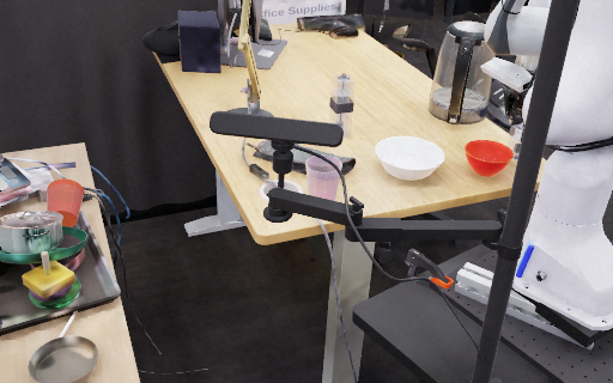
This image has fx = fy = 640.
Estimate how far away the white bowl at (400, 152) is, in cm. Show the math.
Actual size: about 15.3 cm
Edge pixels: (378, 158), (444, 158)
Apparent size = 444 - 378 = 66 px
Depth = focal length * actual size / apparent size = 640 * 15.3 / 66 = 148.4 cm
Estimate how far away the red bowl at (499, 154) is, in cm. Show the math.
Actual size: about 11.0 cm
Edge pixels: (466, 158), (512, 158)
Apparent size = 512 - 466 = 46 px
Depth = focal length * actual size / apparent size = 640 * 11.0 / 46 = 153.0 cm
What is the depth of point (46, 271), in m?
1.148
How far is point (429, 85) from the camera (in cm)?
192.3
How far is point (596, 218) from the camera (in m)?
1.049
